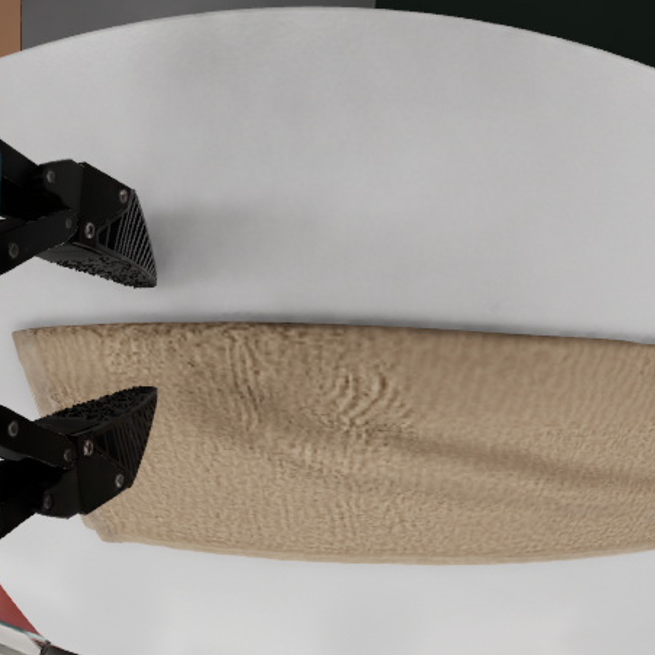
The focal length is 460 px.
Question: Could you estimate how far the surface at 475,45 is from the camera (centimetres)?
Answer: Roughly 14.8 centimetres.

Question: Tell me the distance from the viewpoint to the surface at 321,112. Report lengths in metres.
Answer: Approximately 0.164 metres.

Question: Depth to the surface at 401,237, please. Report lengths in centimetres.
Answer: Estimated at 18.4 centimetres.

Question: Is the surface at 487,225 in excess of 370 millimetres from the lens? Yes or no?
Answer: No.

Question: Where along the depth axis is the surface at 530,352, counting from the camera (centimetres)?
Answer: 19.6 centimetres, roughly.

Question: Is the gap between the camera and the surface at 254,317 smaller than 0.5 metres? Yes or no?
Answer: Yes.

